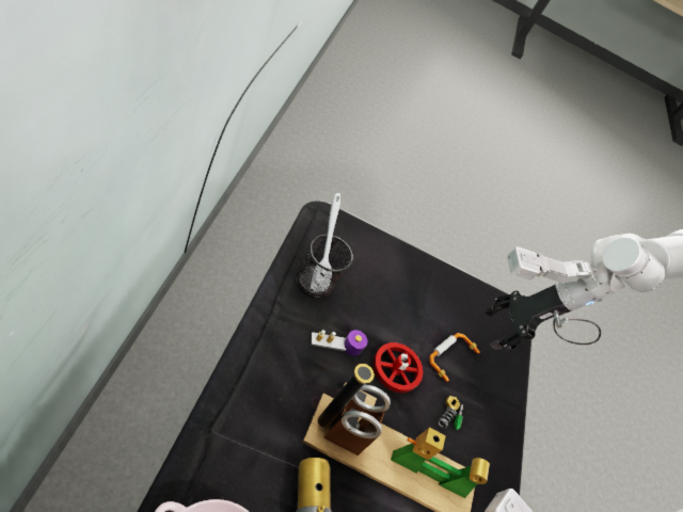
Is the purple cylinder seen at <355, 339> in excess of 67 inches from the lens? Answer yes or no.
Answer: no
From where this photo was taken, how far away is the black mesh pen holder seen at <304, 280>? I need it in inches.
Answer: 45.5 inches
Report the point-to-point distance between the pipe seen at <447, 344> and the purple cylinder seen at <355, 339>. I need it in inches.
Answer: 8.5 inches
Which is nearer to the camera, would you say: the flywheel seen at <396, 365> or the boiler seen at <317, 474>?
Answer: the boiler
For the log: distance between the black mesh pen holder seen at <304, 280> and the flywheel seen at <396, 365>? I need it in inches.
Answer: 9.8 inches
